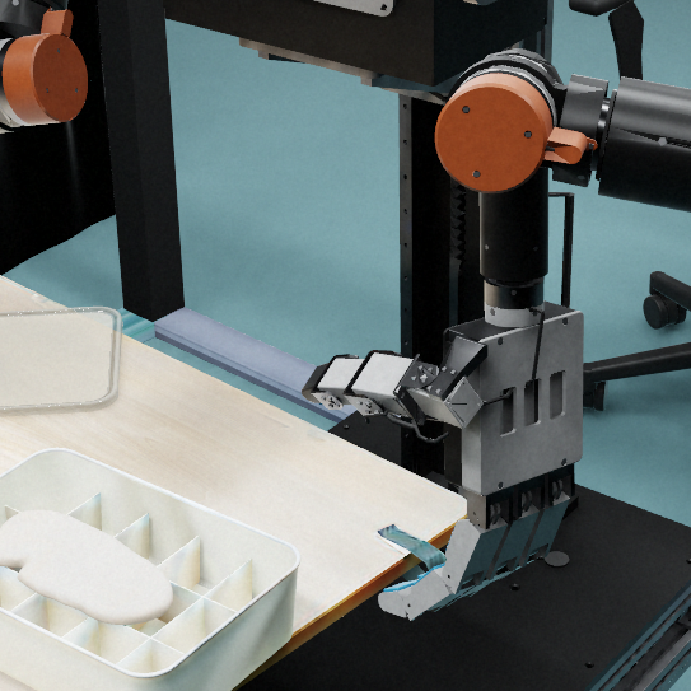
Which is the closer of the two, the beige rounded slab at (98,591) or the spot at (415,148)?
the beige rounded slab at (98,591)

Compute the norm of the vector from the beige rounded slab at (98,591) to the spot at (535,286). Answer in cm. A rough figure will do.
46 centimeters

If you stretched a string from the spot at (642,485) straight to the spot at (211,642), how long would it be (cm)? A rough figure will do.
156 centimeters

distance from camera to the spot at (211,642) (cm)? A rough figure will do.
141 centimeters

